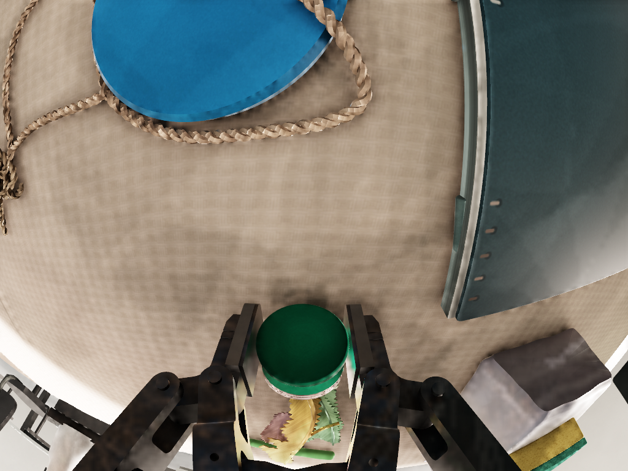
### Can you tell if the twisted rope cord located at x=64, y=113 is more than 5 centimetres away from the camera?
yep

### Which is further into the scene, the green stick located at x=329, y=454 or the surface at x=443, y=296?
the green stick located at x=329, y=454

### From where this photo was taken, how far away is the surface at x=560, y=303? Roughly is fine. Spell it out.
fourteen centimetres

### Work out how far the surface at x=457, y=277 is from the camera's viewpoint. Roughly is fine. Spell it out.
eleven centimetres

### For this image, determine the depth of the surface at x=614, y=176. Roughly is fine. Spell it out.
eight centimetres

